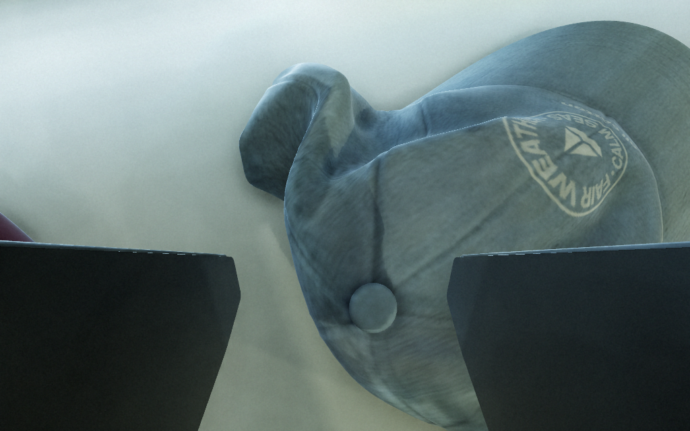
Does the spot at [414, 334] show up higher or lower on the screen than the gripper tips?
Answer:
In the picture, the spot at [414, 334] appears lower than the gripper tips.
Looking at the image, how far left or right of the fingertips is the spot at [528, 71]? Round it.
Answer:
Roughly 4 inches right for the spot at [528, 71].
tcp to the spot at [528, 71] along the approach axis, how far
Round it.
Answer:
6 inches more.
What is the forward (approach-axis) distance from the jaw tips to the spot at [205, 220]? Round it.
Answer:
About 4 inches, forward only.
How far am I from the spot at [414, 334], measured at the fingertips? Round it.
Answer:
It's 2 inches.
